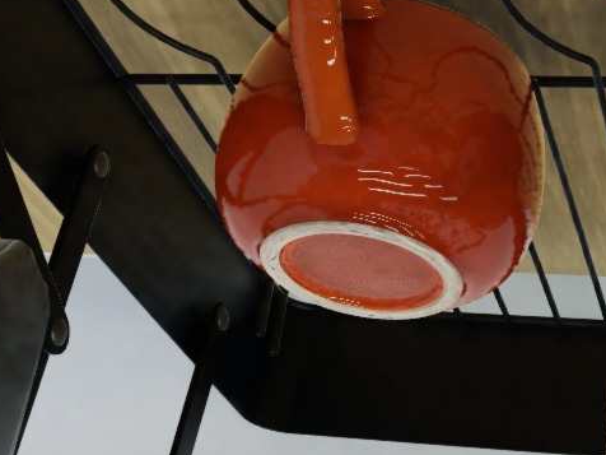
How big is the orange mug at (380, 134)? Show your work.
Actual span ≈ 8.0 cm
Edge pixels: (240, 78), (542, 200)
Span in pixels = √((542 - 240)² + (200 - 78)²) = 326 px
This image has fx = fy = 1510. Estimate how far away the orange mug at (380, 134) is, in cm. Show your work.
Depth = focal length × actual span / span in pixels = 1510 × 8.0 / 326 = 37.1 cm
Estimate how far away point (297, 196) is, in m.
0.354
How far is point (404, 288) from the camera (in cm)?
38.2
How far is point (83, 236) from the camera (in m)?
0.405
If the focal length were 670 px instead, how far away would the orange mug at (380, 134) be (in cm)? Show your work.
Depth = focal length × actual span / span in pixels = 670 × 8.0 / 326 = 16.4 cm
